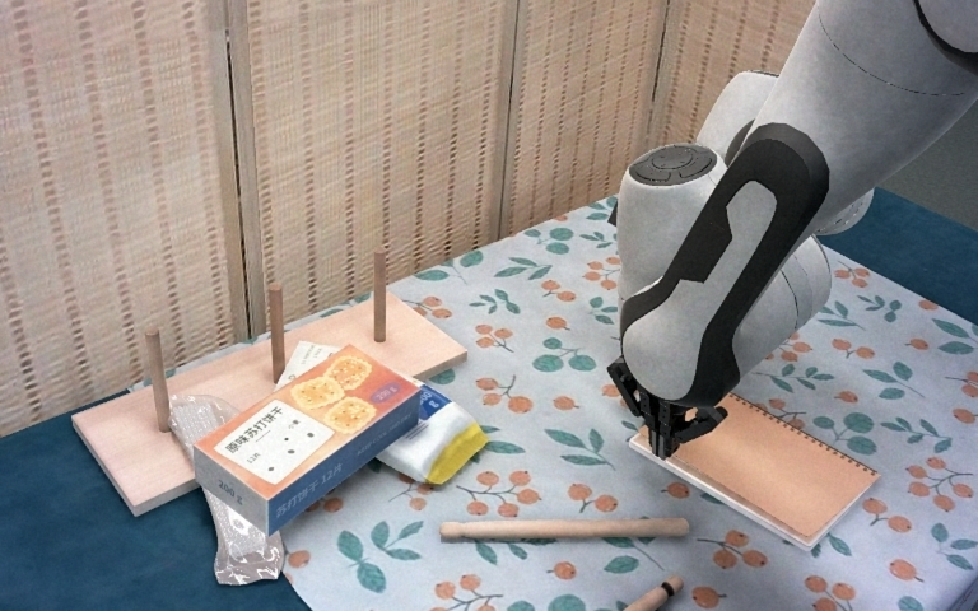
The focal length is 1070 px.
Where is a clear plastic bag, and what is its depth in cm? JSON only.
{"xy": [237, 537], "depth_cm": 94.5}
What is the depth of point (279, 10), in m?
1.24
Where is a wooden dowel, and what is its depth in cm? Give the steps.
Position in the image: (476, 530)
Opposite edges: (439, 530), (688, 527)
Apparent size = sqrt((688 - 439)^2 + (530 - 527)^2) = 249 px
Real size ≈ 23.5 cm
Distance from the camera = focal length * real size / apparent size = 1070 * 23.5 / 249 = 101.0 cm
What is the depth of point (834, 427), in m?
1.17
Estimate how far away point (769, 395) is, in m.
1.21
